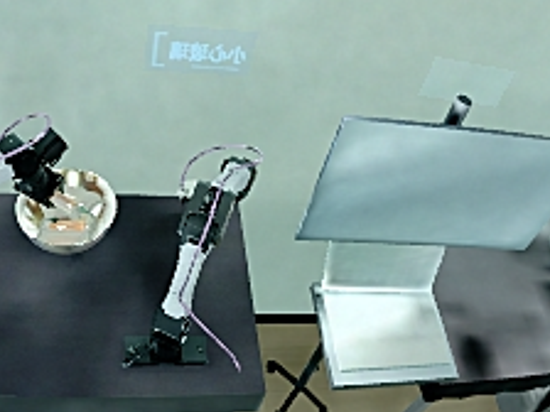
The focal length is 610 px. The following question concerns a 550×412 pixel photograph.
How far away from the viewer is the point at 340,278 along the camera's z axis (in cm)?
157.1

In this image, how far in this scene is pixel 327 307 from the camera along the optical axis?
5.114 ft

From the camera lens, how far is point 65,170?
169.5cm

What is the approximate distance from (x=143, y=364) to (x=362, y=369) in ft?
1.79

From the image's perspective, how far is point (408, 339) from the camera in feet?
5.06

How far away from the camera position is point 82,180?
5.652 ft

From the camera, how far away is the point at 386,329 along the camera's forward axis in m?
1.55

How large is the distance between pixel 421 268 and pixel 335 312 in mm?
264

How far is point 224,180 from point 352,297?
488 millimetres

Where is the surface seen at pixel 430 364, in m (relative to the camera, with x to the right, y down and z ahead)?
(0.403, 0.404, 1.506)

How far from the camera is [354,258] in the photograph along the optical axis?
1537mm

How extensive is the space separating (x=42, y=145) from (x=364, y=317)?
901 millimetres

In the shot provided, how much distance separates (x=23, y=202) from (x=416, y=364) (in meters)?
1.15

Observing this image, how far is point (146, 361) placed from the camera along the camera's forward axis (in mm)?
1465

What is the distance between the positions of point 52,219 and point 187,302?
48.2 centimetres

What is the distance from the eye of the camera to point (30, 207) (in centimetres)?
165.5

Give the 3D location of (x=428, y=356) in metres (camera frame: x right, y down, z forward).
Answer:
(0.399, 0.388, 1.519)

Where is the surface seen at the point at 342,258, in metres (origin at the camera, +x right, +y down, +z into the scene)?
(0.170, 0.132, 1.530)
